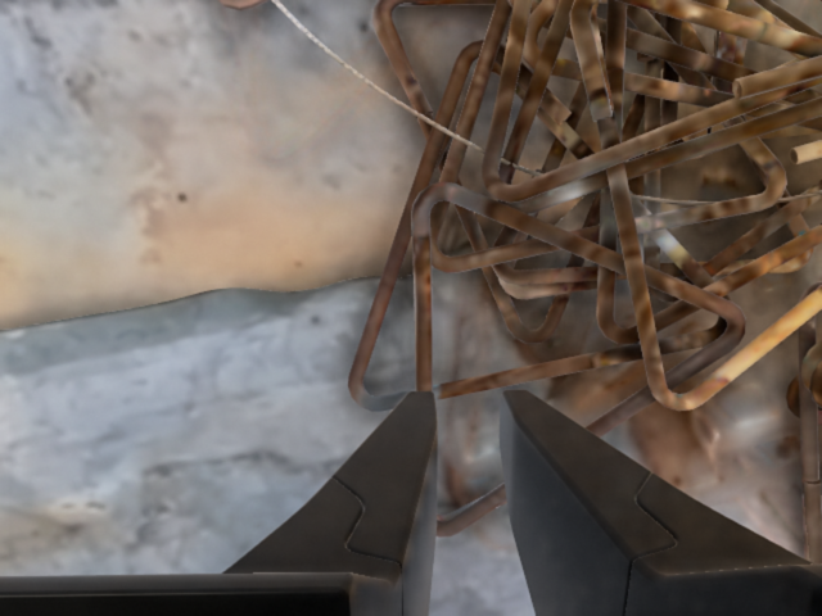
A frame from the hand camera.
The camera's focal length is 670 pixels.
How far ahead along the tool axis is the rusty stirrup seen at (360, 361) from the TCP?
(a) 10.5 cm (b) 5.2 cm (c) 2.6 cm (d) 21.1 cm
a
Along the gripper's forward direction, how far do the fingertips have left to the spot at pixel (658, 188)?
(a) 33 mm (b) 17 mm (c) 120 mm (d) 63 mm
c
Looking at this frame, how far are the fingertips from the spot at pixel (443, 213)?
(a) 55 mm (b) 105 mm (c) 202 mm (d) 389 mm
b
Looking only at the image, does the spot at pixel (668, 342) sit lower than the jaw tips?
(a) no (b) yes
a
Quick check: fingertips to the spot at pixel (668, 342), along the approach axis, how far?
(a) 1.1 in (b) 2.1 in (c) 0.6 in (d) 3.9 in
d
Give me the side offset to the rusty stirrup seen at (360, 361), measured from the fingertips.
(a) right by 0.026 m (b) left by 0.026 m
b
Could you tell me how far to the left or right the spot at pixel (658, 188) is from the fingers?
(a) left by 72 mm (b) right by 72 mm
b
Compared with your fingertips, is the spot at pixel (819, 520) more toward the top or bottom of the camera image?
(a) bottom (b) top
a
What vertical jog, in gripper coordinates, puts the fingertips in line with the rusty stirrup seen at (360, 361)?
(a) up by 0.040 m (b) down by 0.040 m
b
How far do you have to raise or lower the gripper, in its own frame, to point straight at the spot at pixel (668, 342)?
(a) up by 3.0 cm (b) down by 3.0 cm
b
